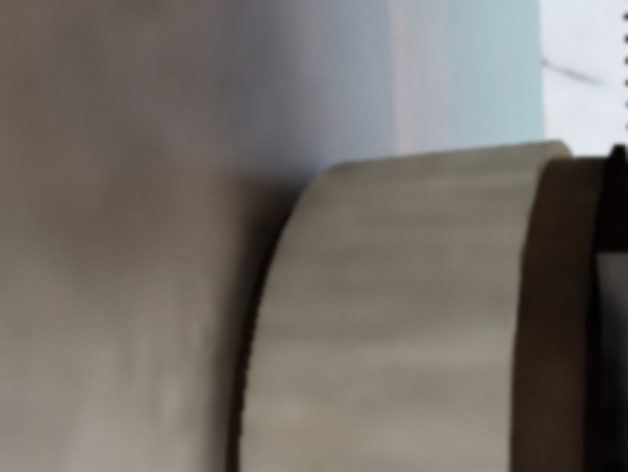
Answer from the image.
- camera to the spot at pixel [567, 226] longer than camera to the spot at pixel [394, 98]?
= No.
- camera to the spot at pixel [335, 333] longer than camera to the spot at pixel [541, 126]?
= No.
- Tell me the distance from the viewpoint to the spot at pixel [131, 122]. Report lengths in cm.
= 12.3
- Range to the spot at pixel [169, 72], in cm?
= 13.1
- i need the depth for the spot at pixel [110, 195]
Report lengths in cm.
= 11.8
